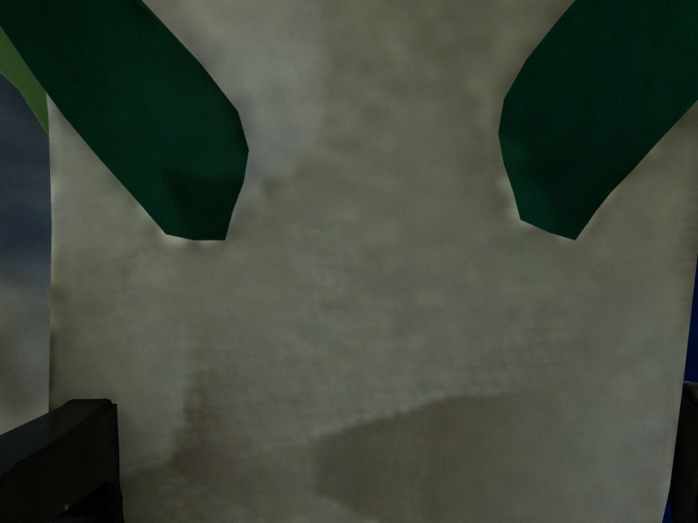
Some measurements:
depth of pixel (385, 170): 103 mm
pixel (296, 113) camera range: 103 mm
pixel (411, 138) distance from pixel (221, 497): 51 mm
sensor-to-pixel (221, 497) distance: 107 mm
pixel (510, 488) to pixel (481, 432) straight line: 8 mm
